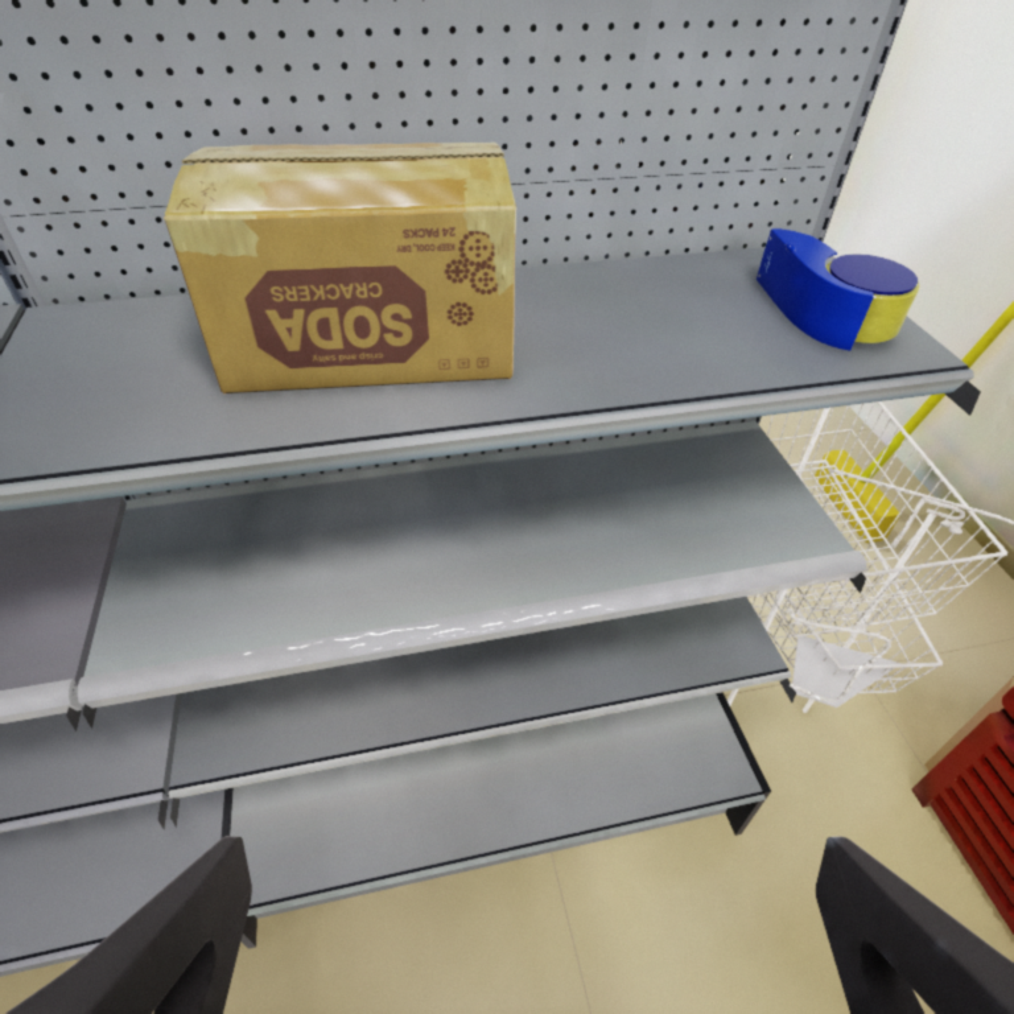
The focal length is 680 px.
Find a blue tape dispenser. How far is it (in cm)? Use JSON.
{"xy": [852, 306], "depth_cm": 63.9}
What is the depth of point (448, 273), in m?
0.545
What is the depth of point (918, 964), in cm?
9.1
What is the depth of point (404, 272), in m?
0.540
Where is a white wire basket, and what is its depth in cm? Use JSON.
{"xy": [956, 530], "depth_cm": 97.2}
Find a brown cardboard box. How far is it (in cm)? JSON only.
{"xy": [338, 242], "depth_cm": 51.6}
